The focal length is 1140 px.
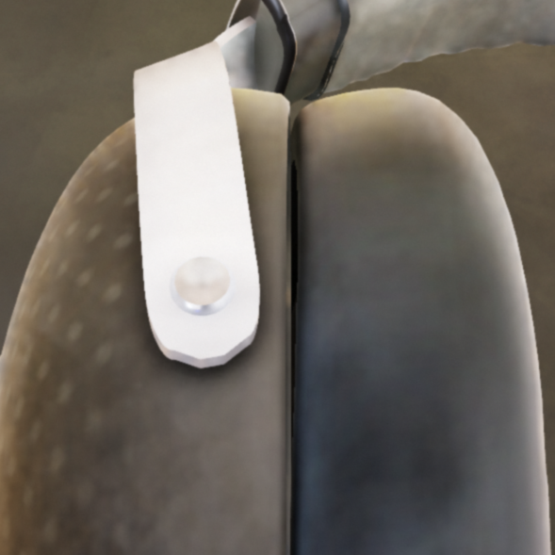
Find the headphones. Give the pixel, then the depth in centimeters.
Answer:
[326,498], 10.0 centimeters

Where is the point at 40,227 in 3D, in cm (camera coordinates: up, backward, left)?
(1.4, -30.7, 6.4)

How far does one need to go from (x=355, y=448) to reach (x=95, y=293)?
0.030m

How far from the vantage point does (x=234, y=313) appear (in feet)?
0.333

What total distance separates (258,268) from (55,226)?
28mm

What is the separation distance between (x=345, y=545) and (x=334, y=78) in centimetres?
13.2

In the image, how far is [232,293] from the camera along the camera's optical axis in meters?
0.102

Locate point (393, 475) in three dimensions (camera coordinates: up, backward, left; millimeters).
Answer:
(-17, -99, -10)

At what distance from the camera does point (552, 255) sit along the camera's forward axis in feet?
1.002

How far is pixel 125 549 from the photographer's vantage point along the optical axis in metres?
0.101

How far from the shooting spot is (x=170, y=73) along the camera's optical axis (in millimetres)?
130

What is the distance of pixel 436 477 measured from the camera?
0.099 meters

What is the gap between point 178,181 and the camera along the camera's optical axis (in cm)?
11.1

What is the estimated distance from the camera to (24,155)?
317mm
